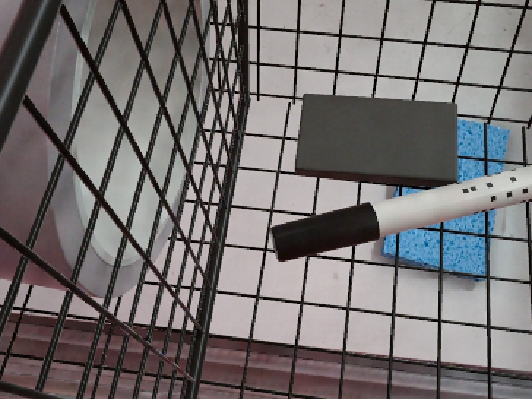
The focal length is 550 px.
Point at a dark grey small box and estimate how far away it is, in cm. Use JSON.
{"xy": [414, 148], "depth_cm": 16.5}
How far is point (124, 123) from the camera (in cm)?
8.0
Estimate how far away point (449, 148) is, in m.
0.164
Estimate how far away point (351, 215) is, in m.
0.152
